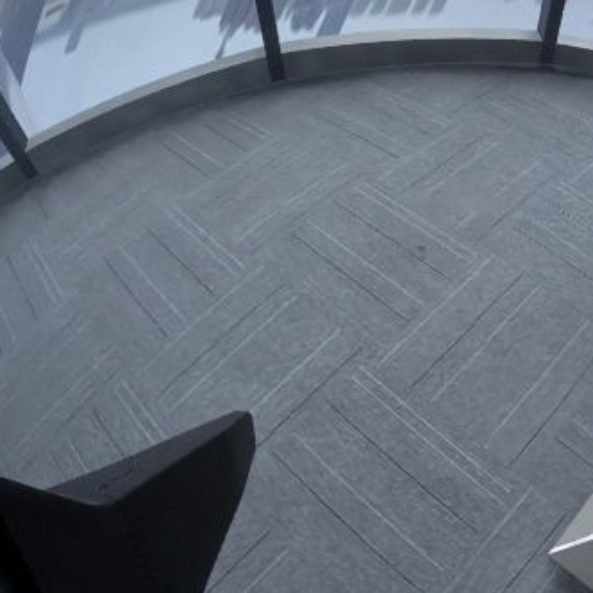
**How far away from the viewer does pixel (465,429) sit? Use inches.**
42.4 inches.

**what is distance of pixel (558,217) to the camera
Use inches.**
Roughly 55.3 inches.

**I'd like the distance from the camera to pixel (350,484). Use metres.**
1.061 metres or so.

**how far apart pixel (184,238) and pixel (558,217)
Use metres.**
Best guess: 1.247 metres.

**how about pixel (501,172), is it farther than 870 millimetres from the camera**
Yes.

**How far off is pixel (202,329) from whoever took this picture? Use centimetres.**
Maybe 140.8 centimetres.

